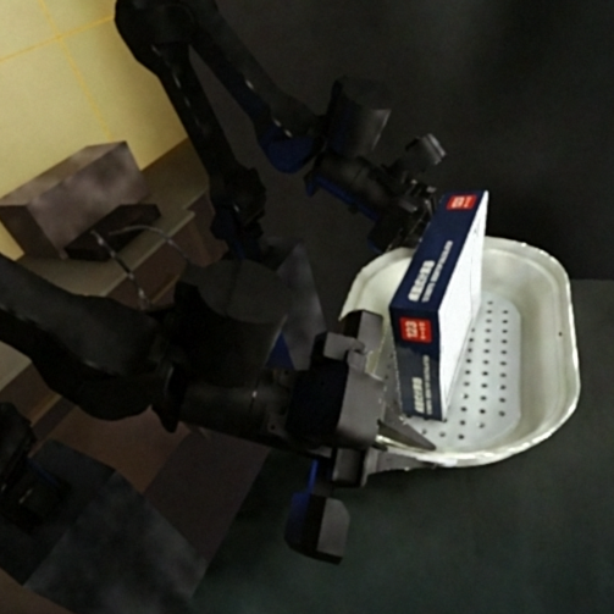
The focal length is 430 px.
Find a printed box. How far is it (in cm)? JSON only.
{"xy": [420, 303], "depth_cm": 31.9}
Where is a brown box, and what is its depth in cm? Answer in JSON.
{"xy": [43, 219], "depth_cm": 107.6}
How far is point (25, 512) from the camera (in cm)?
46.2
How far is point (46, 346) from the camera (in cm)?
27.2
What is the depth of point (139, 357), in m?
0.29
